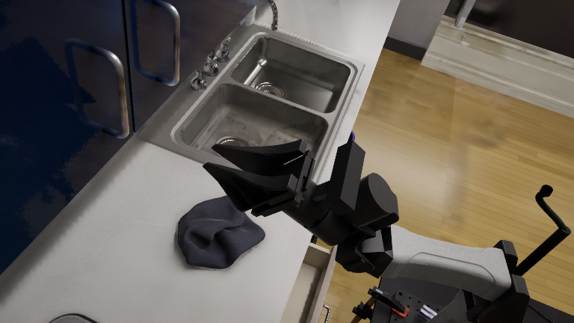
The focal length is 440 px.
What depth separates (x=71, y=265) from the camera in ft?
3.304

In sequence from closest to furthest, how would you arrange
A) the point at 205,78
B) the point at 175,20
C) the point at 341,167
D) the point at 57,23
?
the point at 57,23
the point at 175,20
the point at 341,167
the point at 205,78

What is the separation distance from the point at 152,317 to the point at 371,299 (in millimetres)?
544

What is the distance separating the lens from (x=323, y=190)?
1.820 ft

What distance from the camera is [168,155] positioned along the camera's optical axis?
129.0cm

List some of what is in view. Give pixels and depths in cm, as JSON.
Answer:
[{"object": "dark towel", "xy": [219, 238], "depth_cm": 108.3}]

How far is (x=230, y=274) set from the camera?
106.8 centimetres

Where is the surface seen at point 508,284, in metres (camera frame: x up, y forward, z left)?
(-0.175, 0.623, -0.315)

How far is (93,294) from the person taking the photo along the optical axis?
0.971m

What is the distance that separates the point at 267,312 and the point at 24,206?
0.724 metres

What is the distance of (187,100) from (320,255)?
26.47 inches

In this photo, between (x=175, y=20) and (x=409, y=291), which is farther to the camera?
(x=409, y=291)

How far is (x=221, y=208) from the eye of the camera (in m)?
1.165

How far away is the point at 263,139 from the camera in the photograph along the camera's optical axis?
1.596m

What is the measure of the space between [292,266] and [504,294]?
0.573 m

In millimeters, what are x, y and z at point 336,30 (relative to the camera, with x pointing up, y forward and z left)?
(598, 1996, -227)

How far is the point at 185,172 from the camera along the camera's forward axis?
4.133ft

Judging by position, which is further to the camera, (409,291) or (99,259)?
(409,291)
